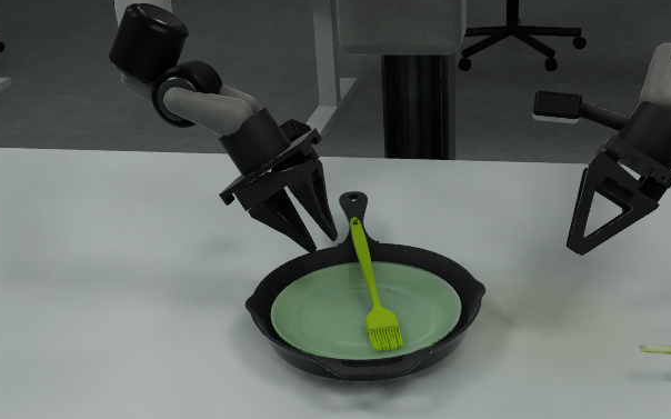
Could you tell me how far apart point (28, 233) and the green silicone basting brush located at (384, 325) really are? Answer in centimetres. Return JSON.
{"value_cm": 51.1}

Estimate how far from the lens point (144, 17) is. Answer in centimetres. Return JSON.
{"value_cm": 86.9}

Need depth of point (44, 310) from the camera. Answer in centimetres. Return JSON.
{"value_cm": 96.5}

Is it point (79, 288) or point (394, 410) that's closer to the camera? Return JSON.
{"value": "point (394, 410)"}

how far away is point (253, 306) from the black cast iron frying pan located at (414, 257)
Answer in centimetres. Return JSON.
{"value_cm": 18.2}

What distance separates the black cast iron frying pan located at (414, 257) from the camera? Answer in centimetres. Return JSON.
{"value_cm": 96.5}

